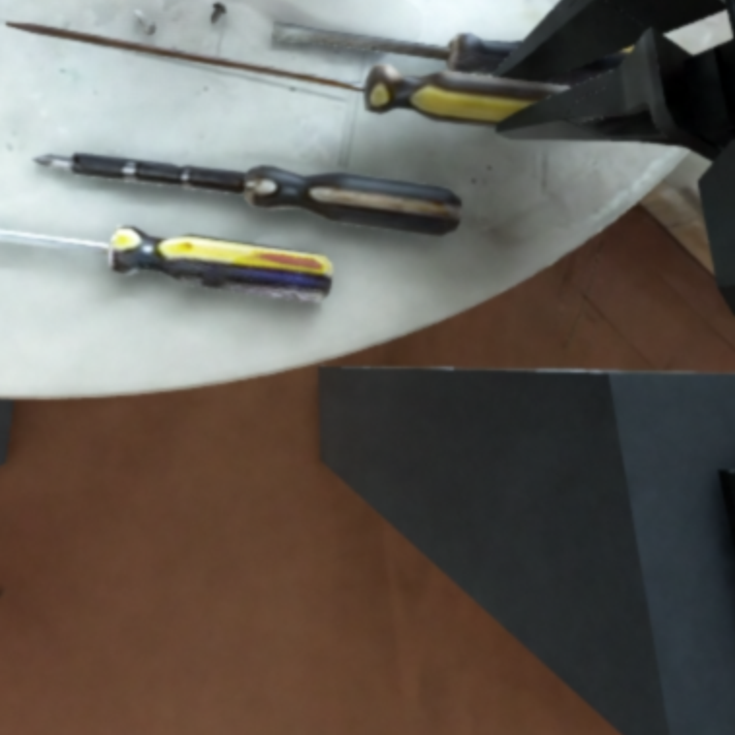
Operator: For this image, is the long screwdriver at 468,105 less than 300 mm away from the camera?
Robot: yes
Operator: Report the depth value at the black screwdriver at 421,218. Tell me briefly.
Robot: Approximately 208 mm.
Operator: So how far away from us is the surface at 582,412 in this picture? Answer in a sentence.
Robot: Its depth is about 278 mm.
Operator: Looking at this photo, what's the depth of the surface at 431,218? Tell me briefly.
Robot: 209 mm.
Operator: What distance separates the black screwdriver at 421,218 from the surface at 590,503? Tell me briefly.
Robot: About 151 mm.
Operator: Check which of the surface at 642,92 and the surface at 545,606 is farther from the camera. Answer in a sentence.
Robot: The surface at 545,606, it's more distant.
Operator: Which is further into the scene, the surface at 652,383 or the surface at 386,445? Answer in a sentence.
Robot: The surface at 386,445 lies farther out.
